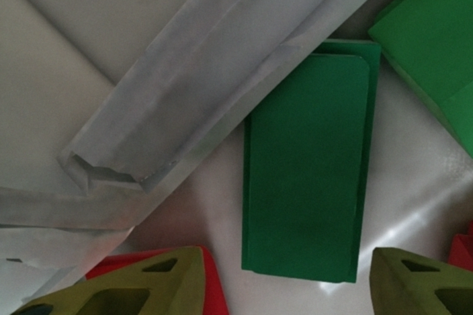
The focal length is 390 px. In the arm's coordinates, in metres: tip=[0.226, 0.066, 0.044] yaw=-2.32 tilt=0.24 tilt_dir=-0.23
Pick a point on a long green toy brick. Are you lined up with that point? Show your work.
Long green toy brick: pixel (328, 148)
Spot straight below the gripper: (286, 249)
Error right in the picture ≈ 0.010 m
Error up in the picture ≈ 0.029 m
Picture right, in the arm's axes = (cos(yaw), sin(yaw)) = (cos(-2.32), sin(-2.32)) = (-0.681, -0.732)
Picture up, in the arm's axes = (-sin(yaw), cos(yaw)) = (0.732, -0.681)
Move = error right × picture right + error up × picture up = 0.010 × (-0.681, -0.732) + 0.029 × (0.732, -0.681) = (0.014, -0.027) m
Target = tip + move = (0.226, 0.066) + (0.014, -0.027) = (0.240, 0.039) m
Length of the move = √(0.014² + (-0.027)²) = 0.030 m
Lined up (within 0.02 m)? 0.030 ≥ 0.02, so no
